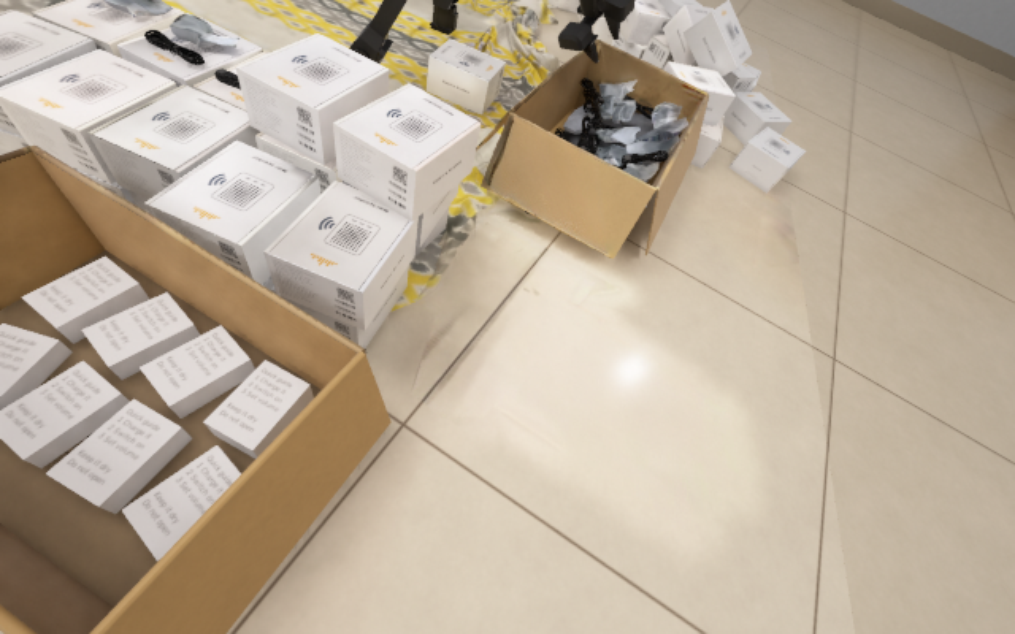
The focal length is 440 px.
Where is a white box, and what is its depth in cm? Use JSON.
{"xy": [776, 152], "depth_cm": 120.6}
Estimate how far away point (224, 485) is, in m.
0.493
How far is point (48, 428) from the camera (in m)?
0.488
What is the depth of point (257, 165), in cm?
60.2
